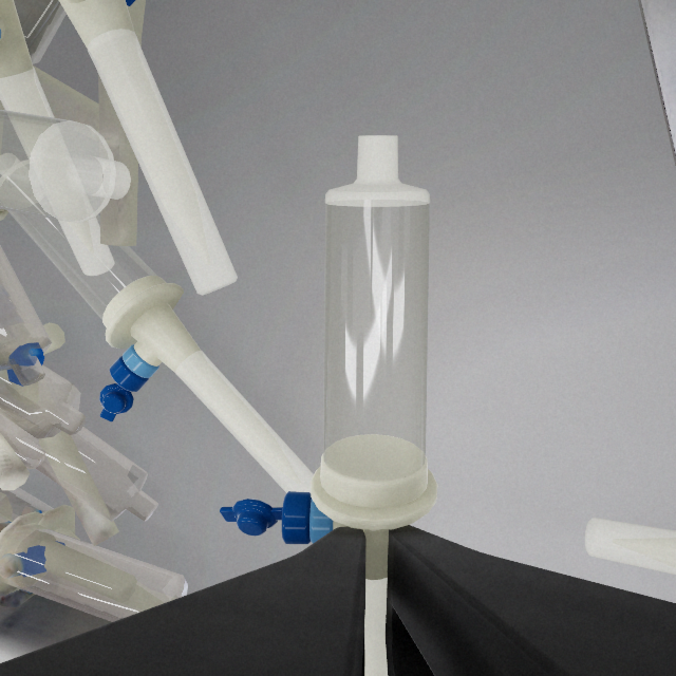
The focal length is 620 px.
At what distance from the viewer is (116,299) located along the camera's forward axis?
0.397ft

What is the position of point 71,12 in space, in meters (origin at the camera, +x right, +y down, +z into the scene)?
(-0.036, -0.043, 0.083)

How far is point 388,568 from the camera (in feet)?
0.288

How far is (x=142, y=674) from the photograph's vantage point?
0.028 meters

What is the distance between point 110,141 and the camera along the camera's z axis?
110 millimetres

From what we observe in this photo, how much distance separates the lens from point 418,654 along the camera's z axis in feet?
0.266

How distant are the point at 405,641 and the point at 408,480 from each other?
0.022 meters

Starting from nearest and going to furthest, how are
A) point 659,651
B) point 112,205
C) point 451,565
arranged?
point 659,651, point 451,565, point 112,205

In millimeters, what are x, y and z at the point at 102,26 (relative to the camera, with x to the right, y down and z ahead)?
(-31, -41, 82)

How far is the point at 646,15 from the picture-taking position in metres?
0.059

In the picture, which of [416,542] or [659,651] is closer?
[659,651]

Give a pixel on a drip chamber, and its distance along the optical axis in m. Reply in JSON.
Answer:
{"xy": [375, 396], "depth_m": 0.078}

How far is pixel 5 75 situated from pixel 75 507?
0.094m

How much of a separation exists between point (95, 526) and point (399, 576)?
0.096m

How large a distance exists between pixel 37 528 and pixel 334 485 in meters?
0.106

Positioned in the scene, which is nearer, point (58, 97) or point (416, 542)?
point (416, 542)

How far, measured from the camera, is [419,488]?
0.084 metres

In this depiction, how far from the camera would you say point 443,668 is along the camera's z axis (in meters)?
0.052
